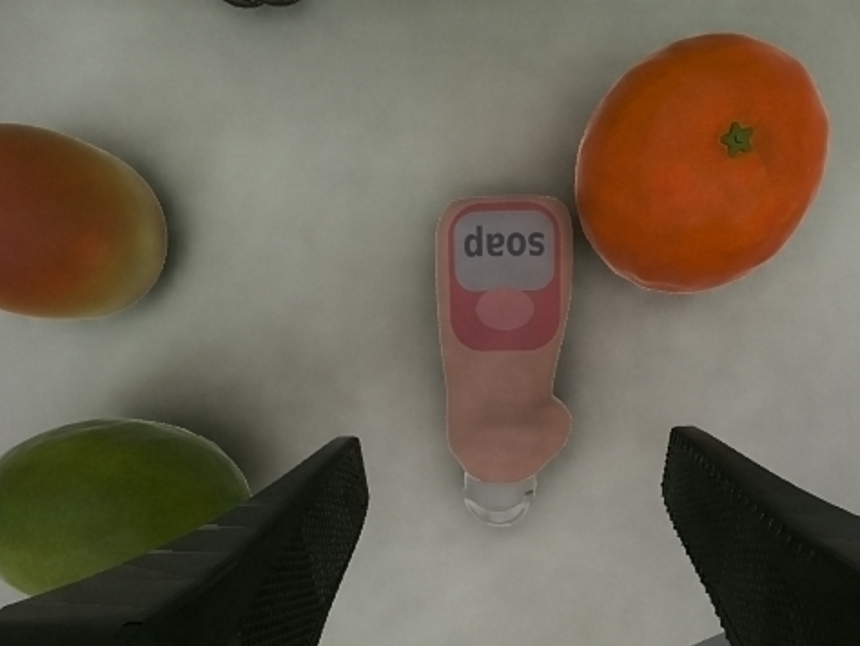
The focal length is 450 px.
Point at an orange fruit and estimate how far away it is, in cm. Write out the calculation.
Location: (712, 113)
Endpoints: (595, 109), (805, 214)
Apparent size = √((805 - 595)² + (214 - 109)²) = 235 px
Physical size ≈ 6.6 cm
Distance = focal length · physical size / apparent size = 450 · 6.6 / 235 = 12.6 cm
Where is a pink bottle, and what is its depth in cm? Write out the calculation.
Location: (508, 351)
Endpoints: (504, 195), (504, 482)
Apparent size = 482 - 195 = 287 px
Physical size ≈ 9.7 cm
Distance = focal length · physical size / apparent size = 450 · 9.7 / 287 = 15.2 cm
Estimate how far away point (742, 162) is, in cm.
11.7
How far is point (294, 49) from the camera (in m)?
0.180
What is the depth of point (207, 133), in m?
0.184
